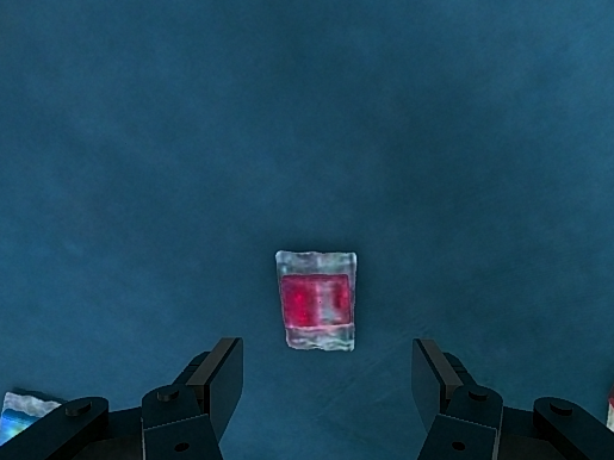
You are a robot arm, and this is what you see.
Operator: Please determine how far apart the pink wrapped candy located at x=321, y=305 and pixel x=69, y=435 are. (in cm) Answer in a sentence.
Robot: The segment joining the pink wrapped candy located at x=321, y=305 and pixel x=69, y=435 has a length of 13.7cm.
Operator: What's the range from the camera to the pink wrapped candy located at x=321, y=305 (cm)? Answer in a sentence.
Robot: The z-distance from the camera to the pink wrapped candy located at x=321, y=305 is 21.5cm.
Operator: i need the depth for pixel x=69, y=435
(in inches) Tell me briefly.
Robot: The camera is separated from pixel x=69, y=435 by 3.6in.
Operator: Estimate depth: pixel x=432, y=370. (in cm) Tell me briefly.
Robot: The camera sees pixel x=432, y=370 at a depth of 11.6cm.
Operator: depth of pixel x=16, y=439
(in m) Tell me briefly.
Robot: The estimated depth of pixel x=16, y=439 from the camera is 0.090m.
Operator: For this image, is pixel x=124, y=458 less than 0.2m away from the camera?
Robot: Yep
